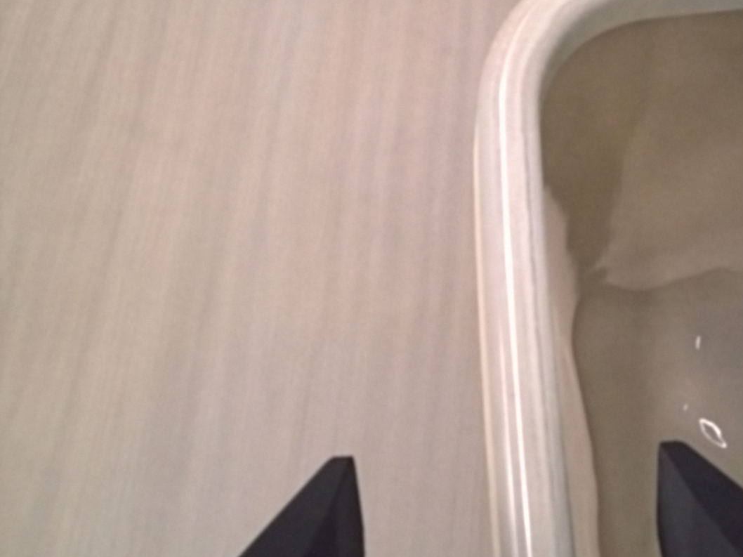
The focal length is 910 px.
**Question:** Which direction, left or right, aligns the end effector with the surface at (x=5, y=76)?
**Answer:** left

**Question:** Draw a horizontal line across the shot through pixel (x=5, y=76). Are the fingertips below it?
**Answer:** yes

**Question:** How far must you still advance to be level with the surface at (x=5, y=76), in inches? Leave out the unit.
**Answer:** 7.8

